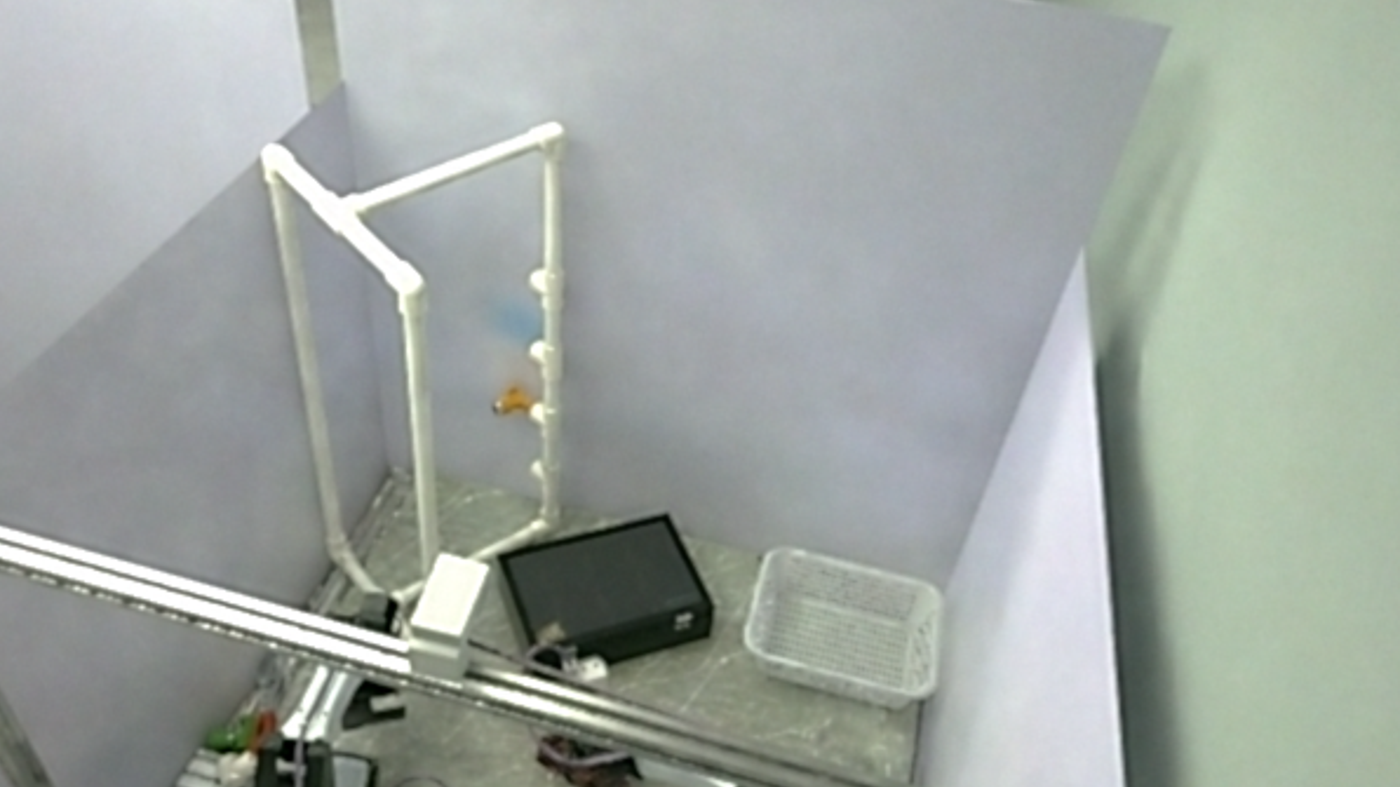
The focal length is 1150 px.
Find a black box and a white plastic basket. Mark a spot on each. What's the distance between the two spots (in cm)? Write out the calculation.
Black box: pixel (644, 564), depth ≈ 218.4 cm
White plastic basket: pixel (773, 581), depth ≈ 224.5 cm
Offset across the image ≈ 25.3 cm
Depth offset = 224.5 − 218.4 = 6.1 cm
Total distance = √(offset across the image² + depth offset²) = √(25.3² + 6.1²) = 26.0 cm
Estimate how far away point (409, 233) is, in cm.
202.7
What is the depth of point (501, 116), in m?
1.828
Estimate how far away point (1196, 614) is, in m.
1.201
